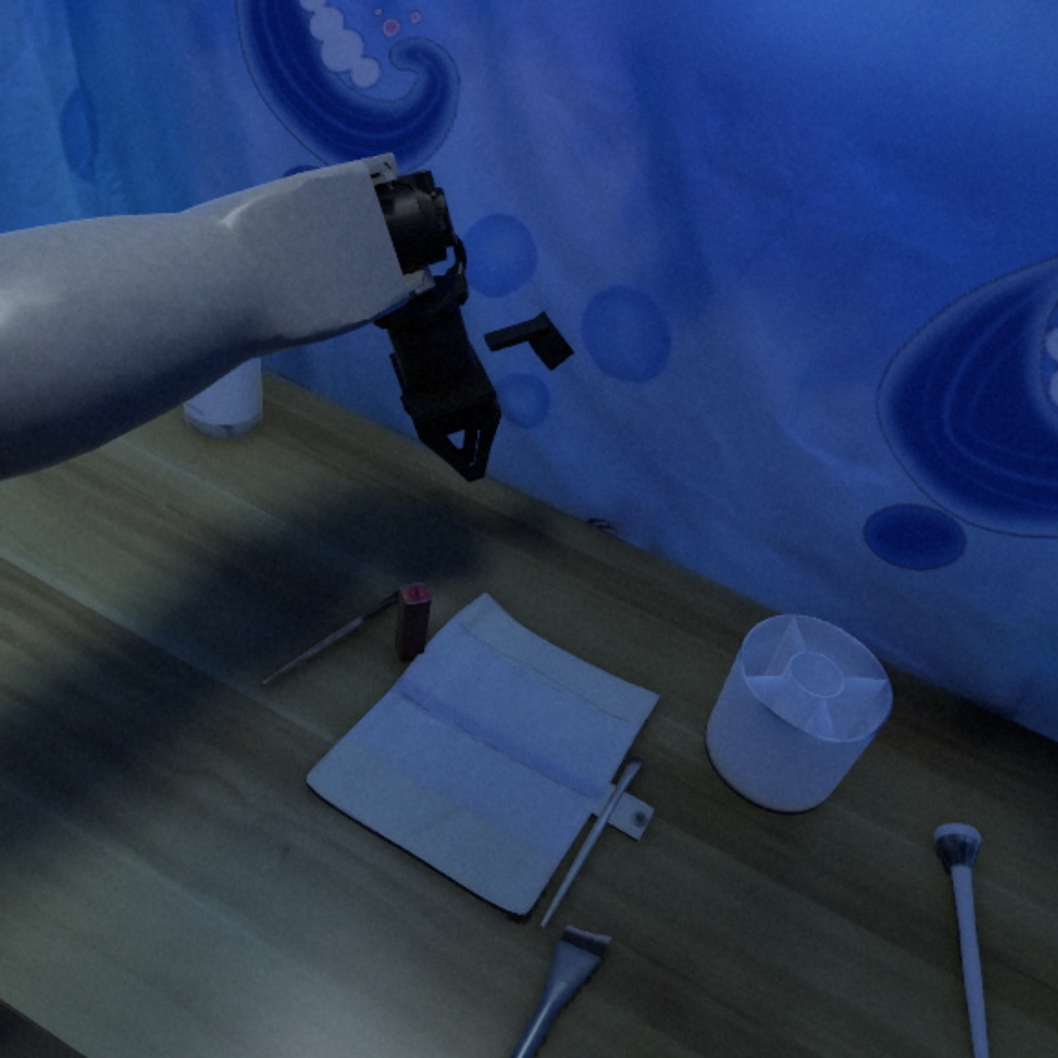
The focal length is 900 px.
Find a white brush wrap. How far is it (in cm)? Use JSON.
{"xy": [483, 772], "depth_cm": 69.6}
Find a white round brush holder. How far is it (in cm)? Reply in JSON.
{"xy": [779, 735], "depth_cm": 66.6}
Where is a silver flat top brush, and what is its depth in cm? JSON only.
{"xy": [585, 945], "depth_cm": 60.9}
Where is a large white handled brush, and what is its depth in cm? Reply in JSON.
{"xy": [957, 847], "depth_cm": 70.3}
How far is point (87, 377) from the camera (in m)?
0.404
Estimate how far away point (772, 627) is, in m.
0.741
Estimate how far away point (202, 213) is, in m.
0.479
